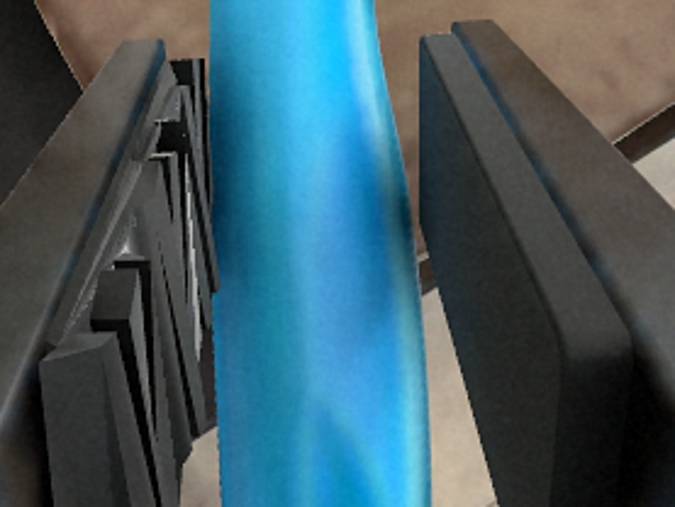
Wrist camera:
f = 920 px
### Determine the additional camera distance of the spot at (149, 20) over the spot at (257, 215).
Around 5.5cm deeper.

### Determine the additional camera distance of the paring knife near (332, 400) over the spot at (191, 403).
Around 2.0cm deeper.

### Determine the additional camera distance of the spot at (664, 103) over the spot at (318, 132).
Around 5.5cm deeper.

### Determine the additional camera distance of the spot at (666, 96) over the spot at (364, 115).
Around 5.2cm deeper.

